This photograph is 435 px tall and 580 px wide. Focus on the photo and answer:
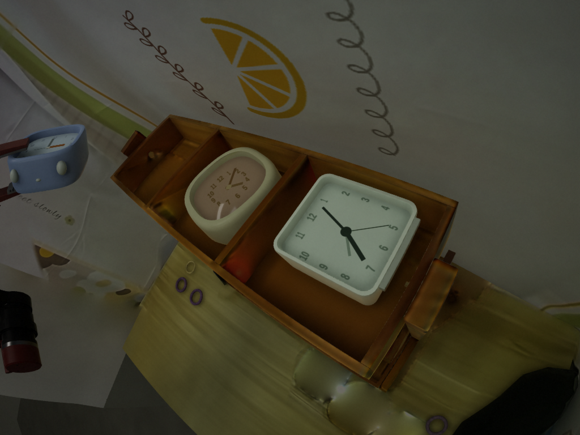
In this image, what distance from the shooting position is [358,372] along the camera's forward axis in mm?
143

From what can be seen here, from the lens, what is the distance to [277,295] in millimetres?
232

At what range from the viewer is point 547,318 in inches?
14.44

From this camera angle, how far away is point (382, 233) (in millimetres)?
203

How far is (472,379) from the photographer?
392 millimetres

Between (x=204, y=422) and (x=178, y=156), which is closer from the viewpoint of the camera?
(x=178, y=156)

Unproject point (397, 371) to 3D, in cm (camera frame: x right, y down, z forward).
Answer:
(18.2, 26.0, 42.5)

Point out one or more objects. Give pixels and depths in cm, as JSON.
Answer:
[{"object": "white square alarm clock", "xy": [343, 212], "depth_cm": 22.3}, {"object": "light blue square alarm clock", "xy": [28, 168], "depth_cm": 20.3}]

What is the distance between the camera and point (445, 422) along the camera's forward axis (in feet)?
1.220

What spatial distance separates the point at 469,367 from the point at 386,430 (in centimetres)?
18.9

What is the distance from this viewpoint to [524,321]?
38.9 centimetres

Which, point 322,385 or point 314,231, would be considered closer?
point 314,231

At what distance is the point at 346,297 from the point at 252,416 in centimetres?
49.1

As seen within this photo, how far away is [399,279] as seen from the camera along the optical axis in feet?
0.677

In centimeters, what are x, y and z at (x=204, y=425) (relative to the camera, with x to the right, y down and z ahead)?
(-20.2, 49.0, 54.8)

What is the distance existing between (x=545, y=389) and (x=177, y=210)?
0.604 meters

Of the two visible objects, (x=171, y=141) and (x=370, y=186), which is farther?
(x=171, y=141)

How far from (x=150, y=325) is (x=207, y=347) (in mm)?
227
